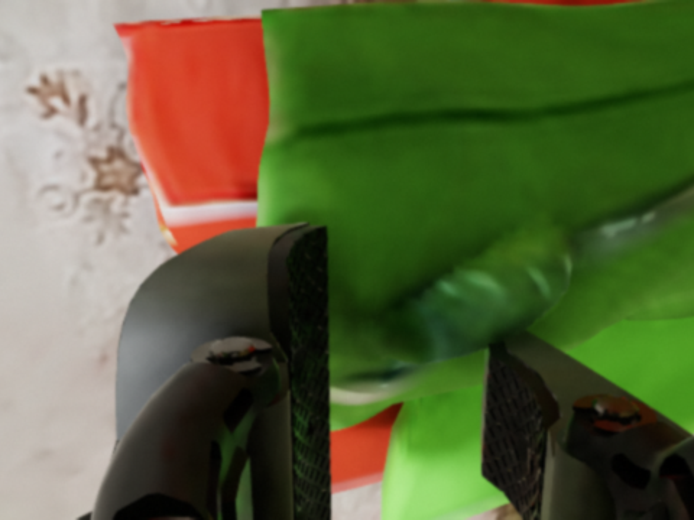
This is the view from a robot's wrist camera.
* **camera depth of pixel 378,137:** 5.4in
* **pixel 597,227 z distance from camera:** 5.3in
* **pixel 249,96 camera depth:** 7.2in
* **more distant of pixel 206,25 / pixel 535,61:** pixel 206,25
